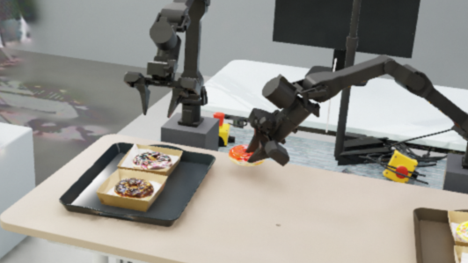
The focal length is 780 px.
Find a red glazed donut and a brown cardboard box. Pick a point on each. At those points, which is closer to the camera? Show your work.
Red glazed donut: at (237, 153), depth ≈ 197.5 cm
Brown cardboard box: at (139, 205), depth ≈ 178.2 cm
Compare the depths: 178.2 < 197.5
Answer: brown cardboard box
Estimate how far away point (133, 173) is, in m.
1.917
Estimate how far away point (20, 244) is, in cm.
342.5
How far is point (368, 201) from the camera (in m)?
1.888
